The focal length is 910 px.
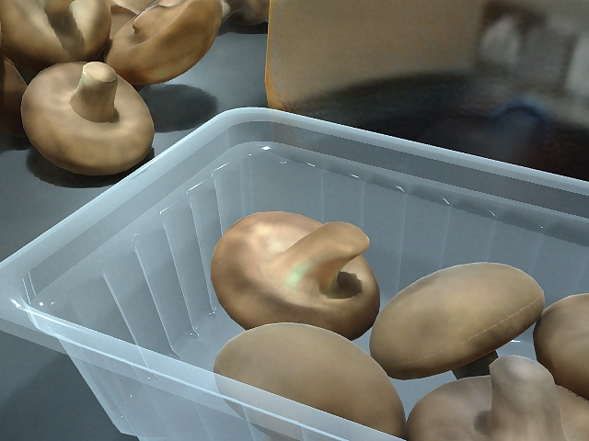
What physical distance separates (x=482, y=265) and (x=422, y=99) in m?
0.09

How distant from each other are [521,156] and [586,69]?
0.03 m

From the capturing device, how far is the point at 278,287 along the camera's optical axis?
8.97 inches

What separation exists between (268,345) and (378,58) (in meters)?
0.14

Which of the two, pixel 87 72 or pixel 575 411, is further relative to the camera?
pixel 87 72

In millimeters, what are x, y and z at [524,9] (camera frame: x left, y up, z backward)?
(-66, 61, -263)

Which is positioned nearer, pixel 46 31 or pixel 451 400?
pixel 451 400

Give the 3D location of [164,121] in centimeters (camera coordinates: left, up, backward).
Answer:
(5.1, 3.9, -35.7)

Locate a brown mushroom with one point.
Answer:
(498,299)

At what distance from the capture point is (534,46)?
26.6 centimetres

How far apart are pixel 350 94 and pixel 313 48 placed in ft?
0.06

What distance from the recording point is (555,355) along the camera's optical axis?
199mm

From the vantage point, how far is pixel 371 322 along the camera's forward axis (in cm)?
23.0

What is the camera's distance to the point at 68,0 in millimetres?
310

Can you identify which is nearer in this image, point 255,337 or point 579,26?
point 255,337

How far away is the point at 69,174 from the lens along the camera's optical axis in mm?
315

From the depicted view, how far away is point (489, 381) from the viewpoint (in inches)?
7.84

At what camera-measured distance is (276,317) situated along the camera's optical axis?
0.22 metres
